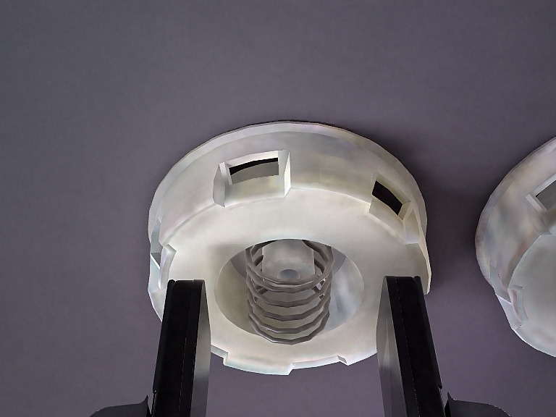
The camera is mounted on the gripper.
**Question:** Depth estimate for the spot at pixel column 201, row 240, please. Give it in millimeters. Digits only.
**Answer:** 137

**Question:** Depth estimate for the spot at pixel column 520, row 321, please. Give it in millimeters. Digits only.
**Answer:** 155

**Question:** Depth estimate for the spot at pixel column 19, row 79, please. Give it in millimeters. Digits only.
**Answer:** 132

